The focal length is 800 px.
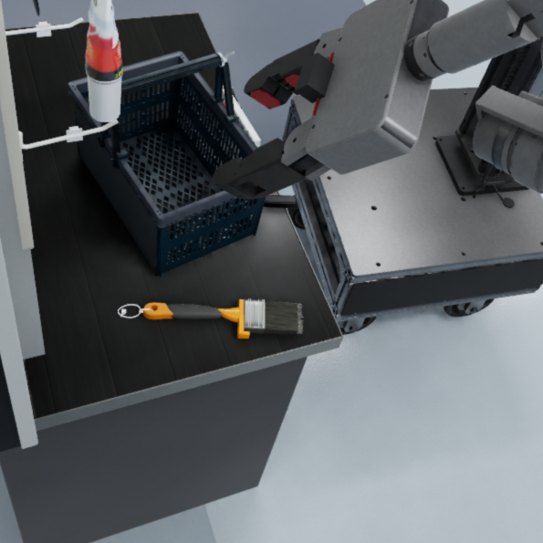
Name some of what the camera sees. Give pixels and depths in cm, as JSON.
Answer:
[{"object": "dark blue crate", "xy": [143, 215], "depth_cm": 117.0}]

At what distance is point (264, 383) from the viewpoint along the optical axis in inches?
52.24

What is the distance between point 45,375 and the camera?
113.0 centimetres

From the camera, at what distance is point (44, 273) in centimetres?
121.7

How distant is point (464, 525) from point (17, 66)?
1322 mm

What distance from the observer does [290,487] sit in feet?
5.896

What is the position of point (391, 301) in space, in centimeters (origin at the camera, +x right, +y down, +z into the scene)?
(26.3, 6.5, 174.7)

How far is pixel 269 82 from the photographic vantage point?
94.0 cm

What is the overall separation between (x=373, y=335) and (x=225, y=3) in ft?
4.300

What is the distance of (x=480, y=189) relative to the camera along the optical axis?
176.7cm

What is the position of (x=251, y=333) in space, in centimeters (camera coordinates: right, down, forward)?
(-2.8, 9.1, 121.0)

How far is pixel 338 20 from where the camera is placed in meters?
2.720

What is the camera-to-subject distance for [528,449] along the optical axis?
1924mm

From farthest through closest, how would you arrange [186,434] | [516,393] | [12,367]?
[516,393] → [186,434] → [12,367]

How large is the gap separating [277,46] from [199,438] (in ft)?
5.126

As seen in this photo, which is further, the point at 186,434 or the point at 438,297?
the point at 438,297

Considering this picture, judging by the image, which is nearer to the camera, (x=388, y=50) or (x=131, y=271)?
(x=388, y=50)

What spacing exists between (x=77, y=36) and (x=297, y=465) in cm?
101.5
